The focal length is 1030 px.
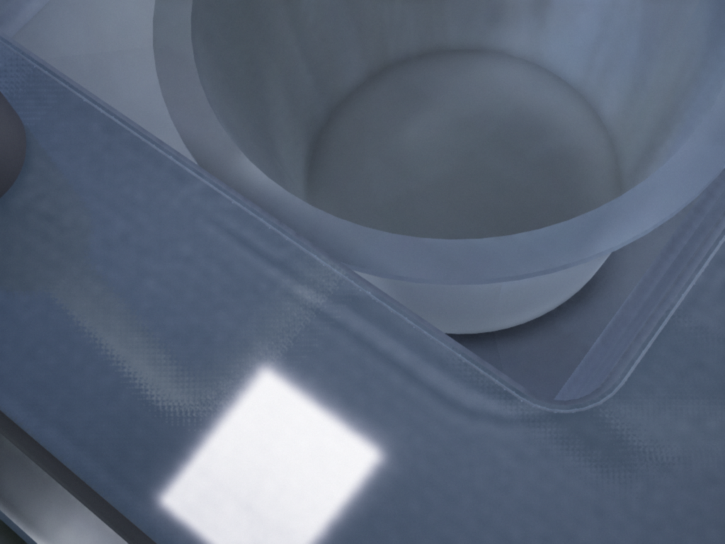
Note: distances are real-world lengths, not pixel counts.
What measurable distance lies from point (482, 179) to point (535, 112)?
0.04m

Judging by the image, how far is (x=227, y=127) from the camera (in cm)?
36.9

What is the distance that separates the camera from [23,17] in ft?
1.82

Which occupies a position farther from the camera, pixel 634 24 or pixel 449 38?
pixel 449 38

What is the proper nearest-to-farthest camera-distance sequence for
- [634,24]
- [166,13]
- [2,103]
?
[2,103] < [166,13] < [634,24]

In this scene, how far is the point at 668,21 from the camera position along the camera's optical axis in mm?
413

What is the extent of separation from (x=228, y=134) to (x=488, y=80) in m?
0.19

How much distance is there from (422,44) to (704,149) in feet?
0.70

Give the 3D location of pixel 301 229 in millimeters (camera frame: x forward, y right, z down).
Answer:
(332, -20, -14)

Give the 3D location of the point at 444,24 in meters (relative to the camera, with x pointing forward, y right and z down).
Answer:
(0.503, 0.040, -0.121)

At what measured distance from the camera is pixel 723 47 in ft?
1.18

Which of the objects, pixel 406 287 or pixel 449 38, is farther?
pixel 449 38

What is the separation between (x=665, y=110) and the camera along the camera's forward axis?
1.384 ft

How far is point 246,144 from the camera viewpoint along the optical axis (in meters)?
0.40

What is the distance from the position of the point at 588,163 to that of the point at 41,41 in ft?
0.97

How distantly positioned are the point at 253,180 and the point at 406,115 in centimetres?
18.0

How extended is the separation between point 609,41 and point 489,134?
0.07 metres

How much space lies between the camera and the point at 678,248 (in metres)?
0.46

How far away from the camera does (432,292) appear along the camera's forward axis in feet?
1.27

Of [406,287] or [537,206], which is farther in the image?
[537,206]

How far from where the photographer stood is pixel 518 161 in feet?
1.60

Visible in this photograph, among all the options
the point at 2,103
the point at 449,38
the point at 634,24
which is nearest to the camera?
the point at 2,103

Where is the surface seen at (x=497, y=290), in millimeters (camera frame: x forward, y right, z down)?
(383, 50, 7)
